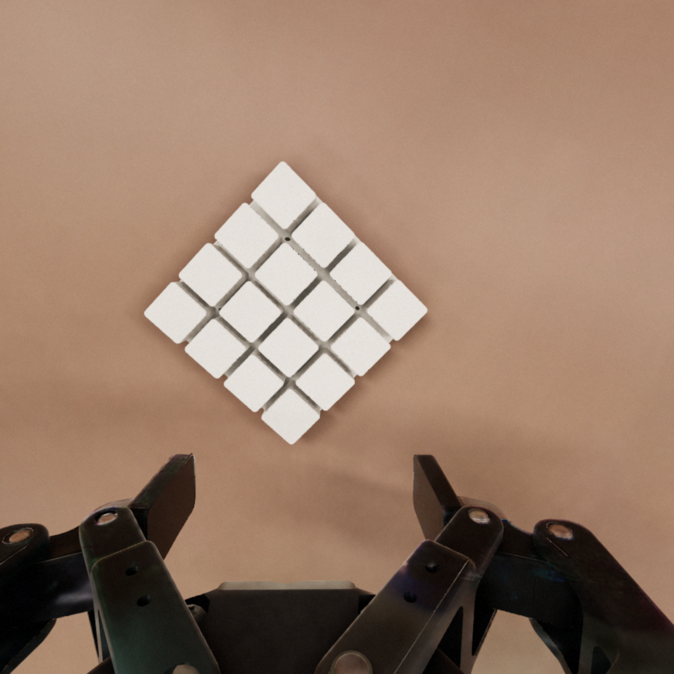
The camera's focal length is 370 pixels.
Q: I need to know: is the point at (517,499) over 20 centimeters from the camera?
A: yes
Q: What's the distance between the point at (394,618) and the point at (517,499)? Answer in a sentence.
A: My estimate is 26.3 centimeters.
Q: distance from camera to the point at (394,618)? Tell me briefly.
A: Depth: 6.5 centimeters.
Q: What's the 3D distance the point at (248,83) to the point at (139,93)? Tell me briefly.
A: About 6.7 centimeters.
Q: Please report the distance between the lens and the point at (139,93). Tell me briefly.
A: Roughly 22.8 centimeters from the viewpoint.
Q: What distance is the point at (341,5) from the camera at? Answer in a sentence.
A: I'd say 22.3 centimeters.
